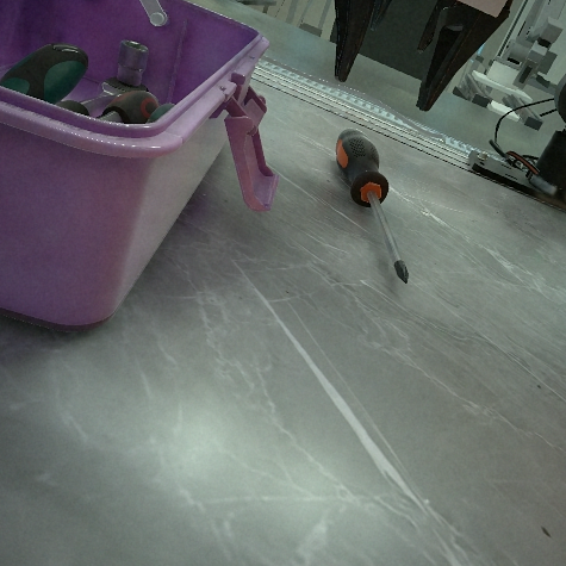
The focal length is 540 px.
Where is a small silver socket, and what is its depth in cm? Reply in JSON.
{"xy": [130, 74], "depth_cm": 34.1}
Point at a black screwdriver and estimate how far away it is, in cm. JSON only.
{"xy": [365, 180], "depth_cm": 35.8}
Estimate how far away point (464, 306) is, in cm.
29.8
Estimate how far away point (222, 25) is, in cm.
35.8
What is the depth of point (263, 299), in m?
0.230
